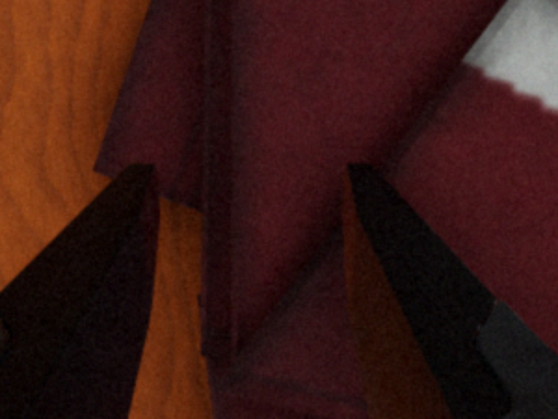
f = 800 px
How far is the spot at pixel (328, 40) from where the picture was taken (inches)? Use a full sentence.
The estimated depth of the spot at pixel (328, 40) from the camera is 4.8 inches.

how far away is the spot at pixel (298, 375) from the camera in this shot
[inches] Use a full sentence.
The distance between the lens and the spot at pixel (298, 375) is 5.6 inches.

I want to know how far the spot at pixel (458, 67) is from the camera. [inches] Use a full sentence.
From where the picture was taken, the spot at pixel (458, 67) is about 4.8 inches away.

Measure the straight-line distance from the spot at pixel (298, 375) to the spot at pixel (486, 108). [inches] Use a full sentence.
Taking depth into account, the spot at pixel (298, 375) and the spot at pixel (486, 108) are 2.2 inches apart.

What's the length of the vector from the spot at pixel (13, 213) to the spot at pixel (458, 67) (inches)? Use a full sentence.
The Euclidean distance from the spot at pixel (13, 213) to the spot at pixel (458, 67) measures 3.5 inches.

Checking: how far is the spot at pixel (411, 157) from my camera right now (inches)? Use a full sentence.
The camera is separated from the spot at pixel (411, 157) by 4.9 inches.

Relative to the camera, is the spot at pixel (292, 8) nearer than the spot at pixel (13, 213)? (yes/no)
yes

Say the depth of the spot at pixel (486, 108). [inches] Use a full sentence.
The camera's distance to the spot at pixel (486, 108) comes out to 4.8 inches.

